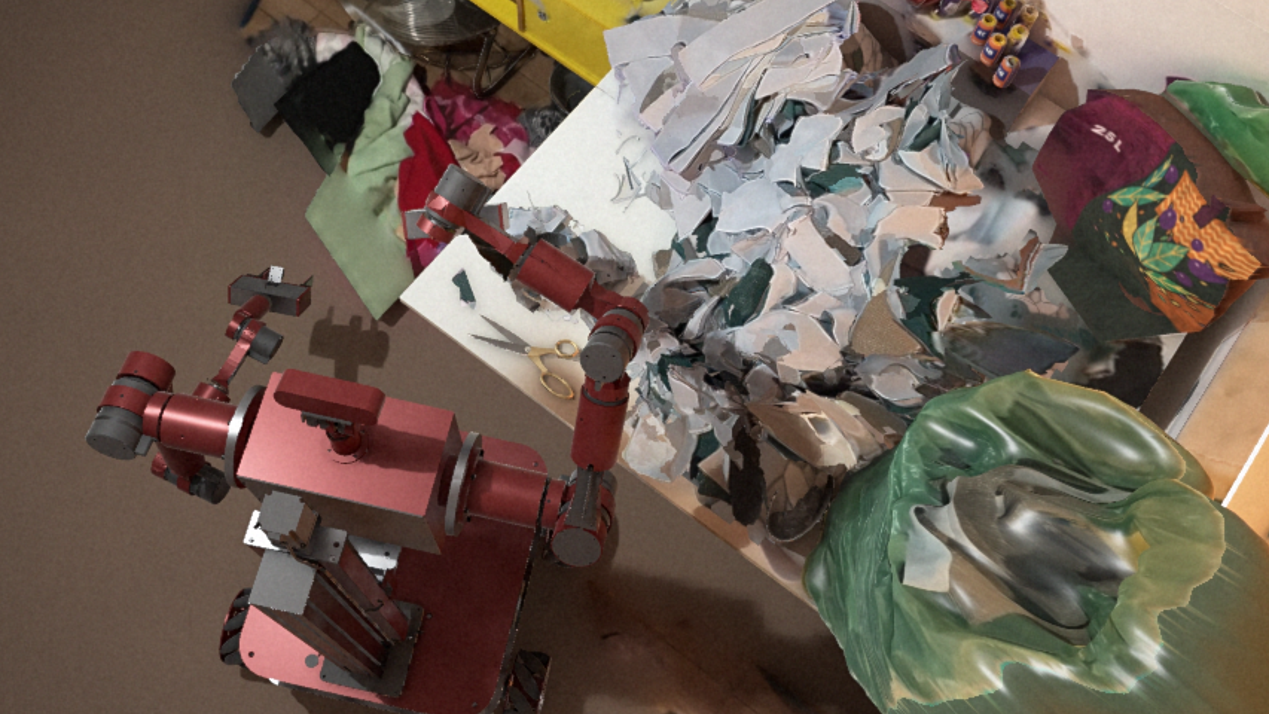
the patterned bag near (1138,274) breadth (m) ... 0.4
